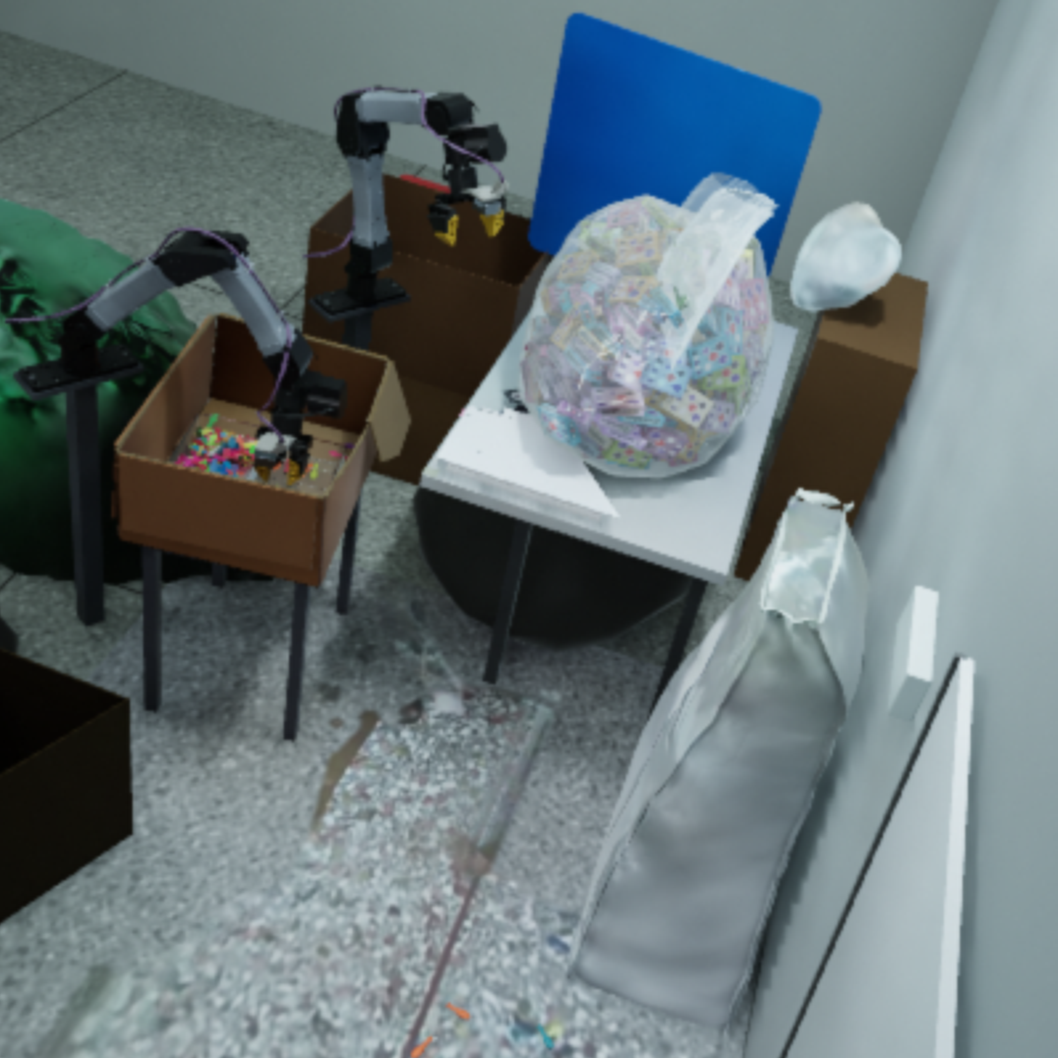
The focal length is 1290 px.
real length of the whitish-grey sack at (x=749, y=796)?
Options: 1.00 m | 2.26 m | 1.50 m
1.00 m
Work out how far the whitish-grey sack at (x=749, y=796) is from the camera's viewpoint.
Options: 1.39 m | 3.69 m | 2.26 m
2.26 m
